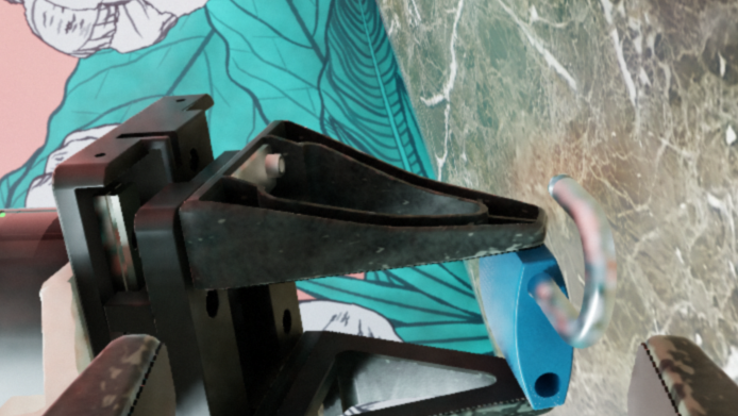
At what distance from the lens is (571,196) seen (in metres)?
0.20

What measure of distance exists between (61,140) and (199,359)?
0.62 meters

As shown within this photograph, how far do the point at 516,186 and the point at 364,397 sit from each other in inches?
10.67

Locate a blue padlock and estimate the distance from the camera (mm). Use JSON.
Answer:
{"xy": [516, 285], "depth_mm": 224}

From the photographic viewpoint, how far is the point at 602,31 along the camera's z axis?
0.35 metres

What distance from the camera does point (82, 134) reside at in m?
0.81

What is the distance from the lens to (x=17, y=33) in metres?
0.82

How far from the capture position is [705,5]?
274 millimetres

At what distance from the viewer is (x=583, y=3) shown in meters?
0.36

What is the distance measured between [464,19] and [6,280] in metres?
0.34

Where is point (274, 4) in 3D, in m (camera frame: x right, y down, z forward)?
(-0.076, -0.165, 0.835)

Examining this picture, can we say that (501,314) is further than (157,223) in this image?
Yes

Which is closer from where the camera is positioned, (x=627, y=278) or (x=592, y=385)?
(x=627, y=278)

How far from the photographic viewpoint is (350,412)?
0.78m

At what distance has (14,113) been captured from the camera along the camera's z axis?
2.647 ft

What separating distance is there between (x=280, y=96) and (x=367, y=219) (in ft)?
1.99

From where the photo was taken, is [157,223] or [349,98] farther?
[349,98]

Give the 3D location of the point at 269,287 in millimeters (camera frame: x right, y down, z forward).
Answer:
(-26, 21, 270)
